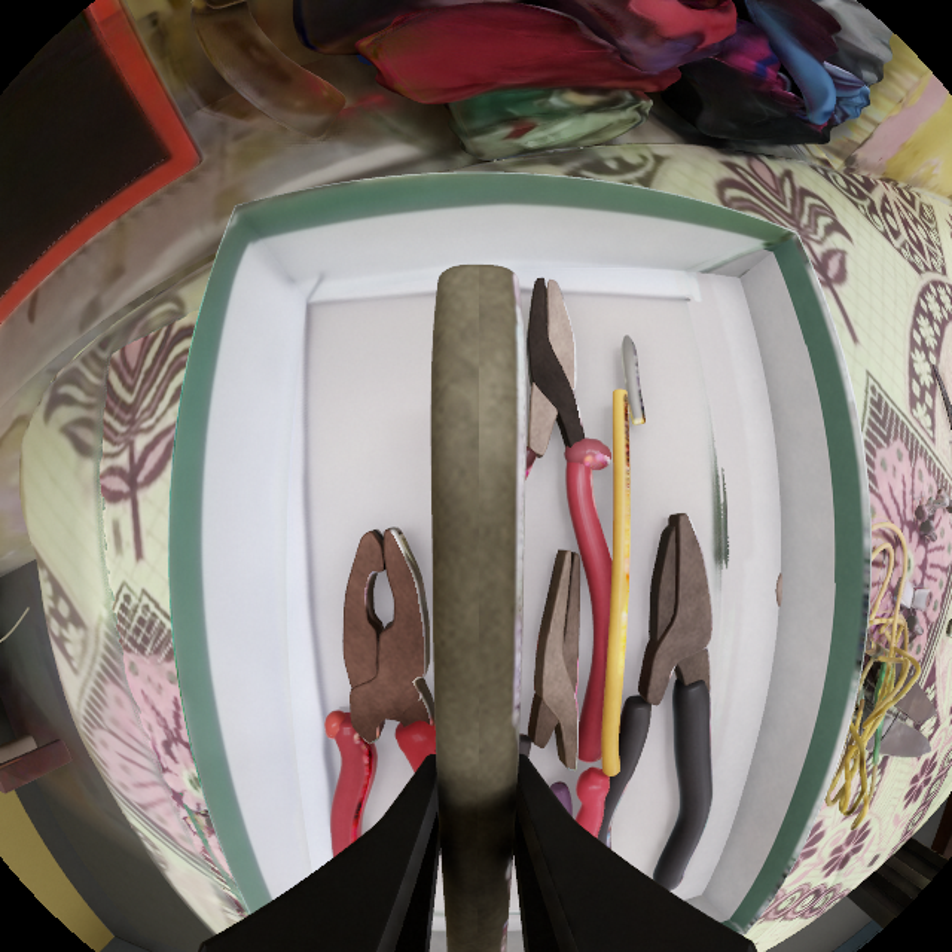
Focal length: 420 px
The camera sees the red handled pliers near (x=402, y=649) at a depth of 5 in.
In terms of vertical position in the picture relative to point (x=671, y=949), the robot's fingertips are further up.
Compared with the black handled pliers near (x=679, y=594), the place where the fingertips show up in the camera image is lower.
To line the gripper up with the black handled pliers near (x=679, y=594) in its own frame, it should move 3 in to the right and 1 in up.
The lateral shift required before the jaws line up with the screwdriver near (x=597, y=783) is 2 in to the right.
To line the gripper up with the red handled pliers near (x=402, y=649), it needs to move 1 in to the left.
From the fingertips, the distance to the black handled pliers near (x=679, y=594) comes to 4 in.
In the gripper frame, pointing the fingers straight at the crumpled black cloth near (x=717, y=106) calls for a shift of 6 in to the right and 12 in up.
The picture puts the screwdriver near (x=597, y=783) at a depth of 5 in.
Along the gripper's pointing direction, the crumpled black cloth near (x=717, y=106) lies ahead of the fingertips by 5 in.
